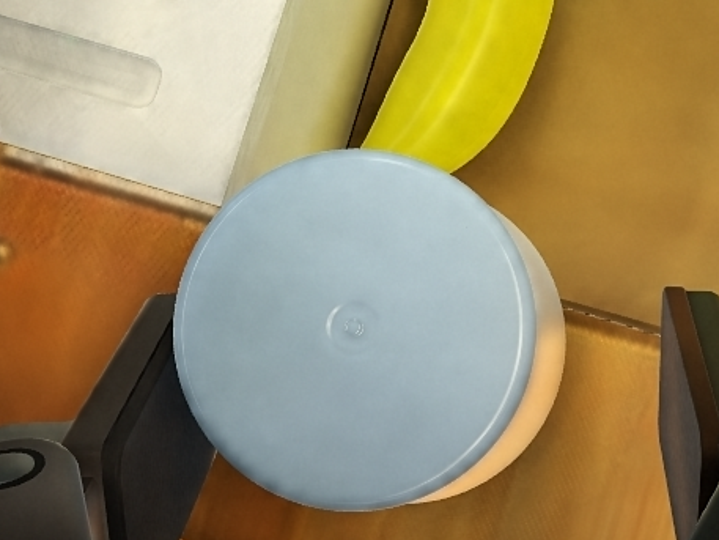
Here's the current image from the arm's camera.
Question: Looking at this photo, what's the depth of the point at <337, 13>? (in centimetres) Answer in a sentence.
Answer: The camera sees the point at <337, 13> at a depth of 26.3 cm.

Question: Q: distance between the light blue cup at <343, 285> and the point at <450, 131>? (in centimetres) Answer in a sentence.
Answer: The distance of the light blue cup at <343, 285> from the point at <450, 131> is about 14.8 cm.

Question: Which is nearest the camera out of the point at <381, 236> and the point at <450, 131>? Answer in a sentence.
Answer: The point at <381, 236> and the point at <450, 131> differ in depth, and the closer of them is the point at <381, 236>.

